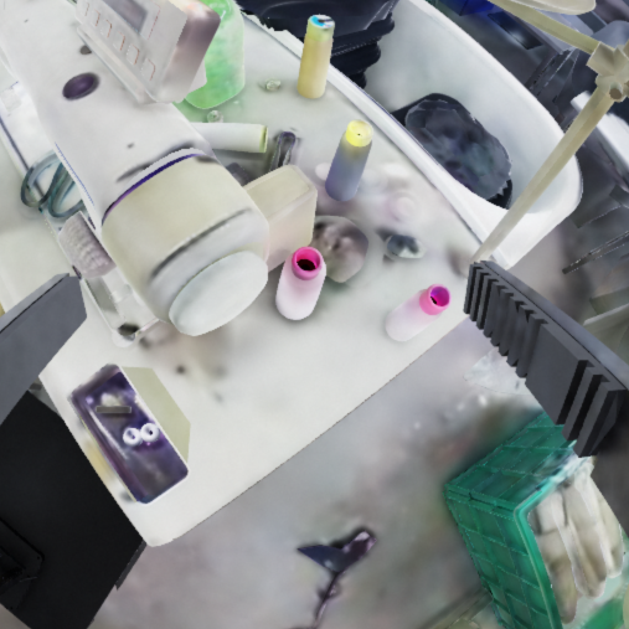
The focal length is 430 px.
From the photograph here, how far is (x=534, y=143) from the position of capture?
66.0 cm

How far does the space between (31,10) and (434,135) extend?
558mm

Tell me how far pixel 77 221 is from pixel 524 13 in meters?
0.36

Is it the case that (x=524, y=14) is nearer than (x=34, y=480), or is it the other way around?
(x=524, y=14)

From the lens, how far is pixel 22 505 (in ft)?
2.35

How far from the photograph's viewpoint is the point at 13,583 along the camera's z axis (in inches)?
23.46

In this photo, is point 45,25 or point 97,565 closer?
point 45,25

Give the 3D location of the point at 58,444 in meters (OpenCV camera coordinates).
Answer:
(-0.545, 0.268, 0.767)

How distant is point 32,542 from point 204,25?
99.4 centimetres

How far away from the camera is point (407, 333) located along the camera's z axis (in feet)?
1.39

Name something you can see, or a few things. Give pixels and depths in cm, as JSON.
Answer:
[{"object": "pink spool", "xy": [300, 299], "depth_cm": 38.3}, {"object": "thread stand", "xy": [618, 67], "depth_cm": 19.7}, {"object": "white sewing machine", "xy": [168, 176], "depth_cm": 24.8}]

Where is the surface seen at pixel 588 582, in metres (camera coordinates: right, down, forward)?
(0.760, 0.665, 0.816)

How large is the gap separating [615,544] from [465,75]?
1.20m

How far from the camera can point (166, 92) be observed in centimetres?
23.4

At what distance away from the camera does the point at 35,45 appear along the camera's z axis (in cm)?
25.5

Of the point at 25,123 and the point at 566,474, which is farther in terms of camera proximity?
the point at 566,474

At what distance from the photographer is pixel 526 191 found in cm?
34.5

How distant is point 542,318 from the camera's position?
0.07m
